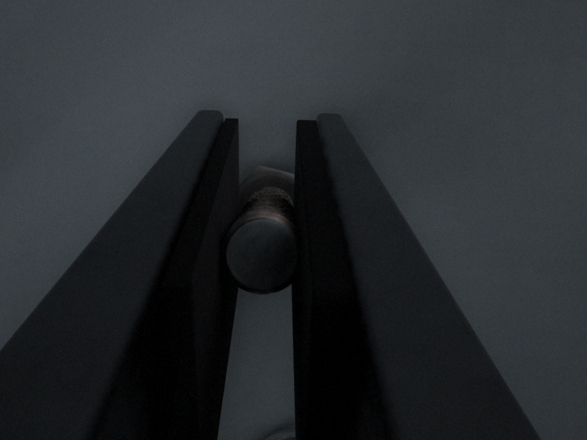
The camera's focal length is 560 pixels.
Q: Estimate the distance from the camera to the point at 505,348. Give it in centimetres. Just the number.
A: 12.6
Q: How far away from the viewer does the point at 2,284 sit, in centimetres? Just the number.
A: 12.2
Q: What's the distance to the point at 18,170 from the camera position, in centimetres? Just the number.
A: 11.9
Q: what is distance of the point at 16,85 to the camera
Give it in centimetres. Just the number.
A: 11.7
